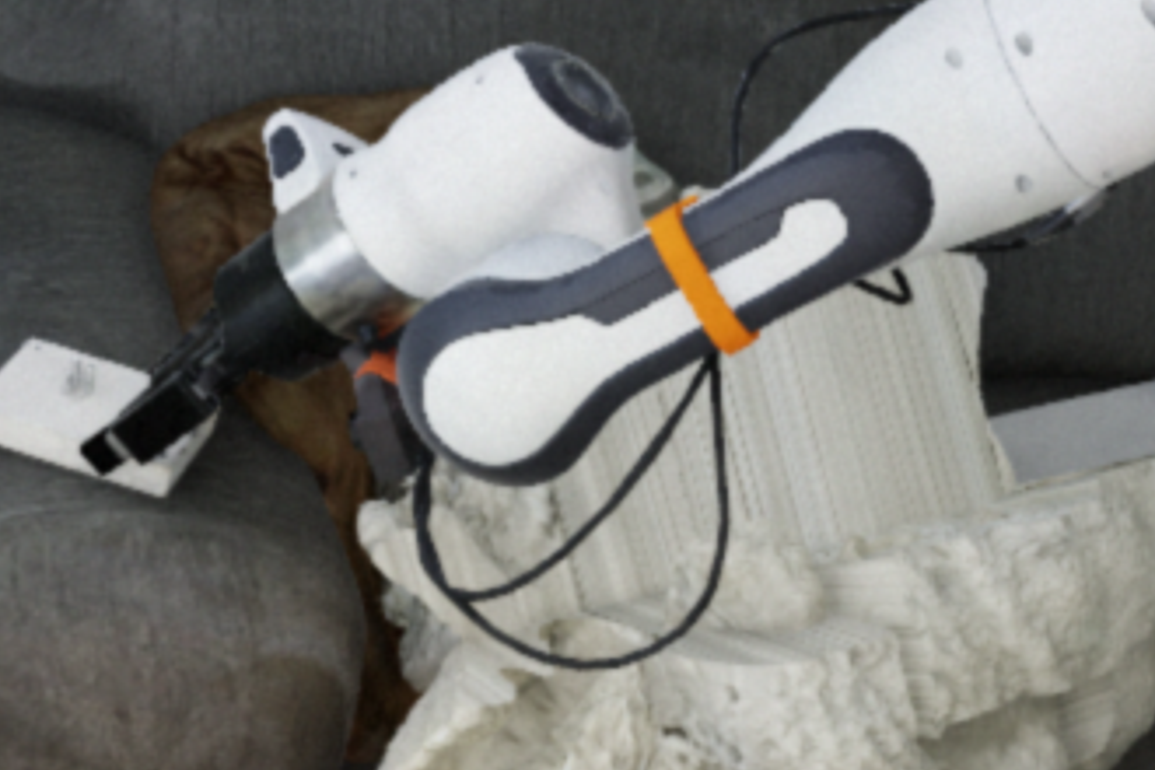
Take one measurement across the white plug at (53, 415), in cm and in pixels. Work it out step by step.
Actual size ≈ 6.6 cm
Edges: (39, 458), (75, 350)
Apparent size = √((75 − 39)² + (458 − 350)²) = 114 px
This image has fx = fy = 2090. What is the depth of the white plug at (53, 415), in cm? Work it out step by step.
Depth = focal length × actual size / apparent size = 2090 × 6.6 / 114 = 121.0 cm
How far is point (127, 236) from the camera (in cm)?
138.7
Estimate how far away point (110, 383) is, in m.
1.203
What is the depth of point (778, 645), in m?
1.160
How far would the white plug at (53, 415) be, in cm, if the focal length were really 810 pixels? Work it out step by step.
Depth = focal length × actual size / apparent size = 810 × 6.6 / 114 = 46.9 cm
